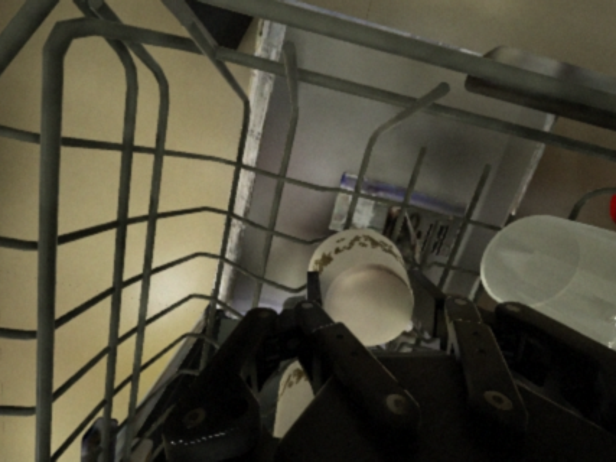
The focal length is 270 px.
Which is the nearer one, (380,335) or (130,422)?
(380,335)

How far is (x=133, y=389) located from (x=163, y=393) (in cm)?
26.2

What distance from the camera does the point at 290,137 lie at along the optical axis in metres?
0.165

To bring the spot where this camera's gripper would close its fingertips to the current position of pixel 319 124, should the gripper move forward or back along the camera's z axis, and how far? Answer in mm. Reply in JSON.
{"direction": "forward", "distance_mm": 315}

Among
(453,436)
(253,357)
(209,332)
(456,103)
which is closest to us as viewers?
(453,436)

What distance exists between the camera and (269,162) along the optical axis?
49.4cm

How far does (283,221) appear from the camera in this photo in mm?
529

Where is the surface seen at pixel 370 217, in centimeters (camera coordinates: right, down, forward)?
(11.8, -2.6, 51.8)

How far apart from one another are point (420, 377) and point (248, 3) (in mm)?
122

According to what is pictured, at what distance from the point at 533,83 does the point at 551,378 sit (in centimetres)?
10.0

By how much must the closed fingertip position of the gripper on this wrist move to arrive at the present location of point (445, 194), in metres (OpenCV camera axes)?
(0.226, -0.101, 0.348)

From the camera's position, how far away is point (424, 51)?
0.270 feet

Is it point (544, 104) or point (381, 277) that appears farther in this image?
point (381, 277)

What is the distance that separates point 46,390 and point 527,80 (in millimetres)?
204

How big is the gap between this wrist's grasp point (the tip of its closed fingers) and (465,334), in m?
0.080

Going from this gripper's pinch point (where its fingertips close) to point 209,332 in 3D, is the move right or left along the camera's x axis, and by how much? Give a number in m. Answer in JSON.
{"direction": "left", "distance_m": 0.114}

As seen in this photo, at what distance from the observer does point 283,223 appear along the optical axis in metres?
0.530

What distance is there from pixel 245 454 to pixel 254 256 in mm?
488

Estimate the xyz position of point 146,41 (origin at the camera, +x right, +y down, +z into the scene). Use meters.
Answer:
(-0.057, -0.067, 0.095)

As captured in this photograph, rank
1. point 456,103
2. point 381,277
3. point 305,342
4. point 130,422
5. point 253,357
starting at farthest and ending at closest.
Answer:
point 456,103 → point 130,422 → point 381,277 → point 305,342 → point 253,357

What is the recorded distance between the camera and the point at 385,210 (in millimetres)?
515

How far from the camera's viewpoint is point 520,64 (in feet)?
0.278

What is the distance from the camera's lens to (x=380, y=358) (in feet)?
0.293

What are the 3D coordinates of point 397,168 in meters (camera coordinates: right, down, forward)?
(0.165, -0.116, 0.503)

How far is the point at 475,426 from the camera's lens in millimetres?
66

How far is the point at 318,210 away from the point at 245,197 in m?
0.139
